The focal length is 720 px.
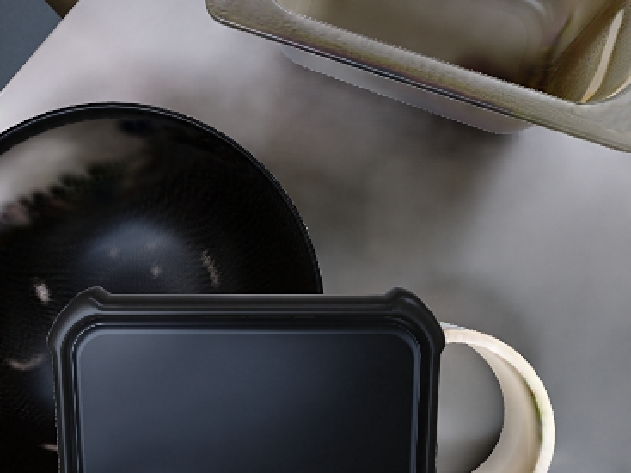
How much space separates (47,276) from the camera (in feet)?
1.121

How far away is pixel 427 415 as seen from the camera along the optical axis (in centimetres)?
14.8

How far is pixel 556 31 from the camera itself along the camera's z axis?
377mm

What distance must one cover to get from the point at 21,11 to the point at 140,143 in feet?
3.008

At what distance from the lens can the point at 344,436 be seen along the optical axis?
0.485 ft

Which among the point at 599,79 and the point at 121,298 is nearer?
the point at 121,298

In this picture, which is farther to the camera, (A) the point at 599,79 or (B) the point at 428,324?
(A) the point at 599,79

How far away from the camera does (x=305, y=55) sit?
0.338 meters

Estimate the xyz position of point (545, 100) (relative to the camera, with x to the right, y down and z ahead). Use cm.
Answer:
(8.6, -5.0, 28.2)

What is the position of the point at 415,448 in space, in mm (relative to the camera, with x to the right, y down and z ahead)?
(21, 44, 149)

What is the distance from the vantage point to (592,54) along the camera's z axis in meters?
0.332

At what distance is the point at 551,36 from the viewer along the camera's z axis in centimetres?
37.8

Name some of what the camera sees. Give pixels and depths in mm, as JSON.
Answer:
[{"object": "tape roll", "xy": [525, 439], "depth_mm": 341}]

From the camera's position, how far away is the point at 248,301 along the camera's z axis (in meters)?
0.144

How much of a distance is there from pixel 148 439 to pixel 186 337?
0.92 inches

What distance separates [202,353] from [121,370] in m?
0.017

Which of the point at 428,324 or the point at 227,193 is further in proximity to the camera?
the point at 227,193

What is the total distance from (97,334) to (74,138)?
18.8 cm
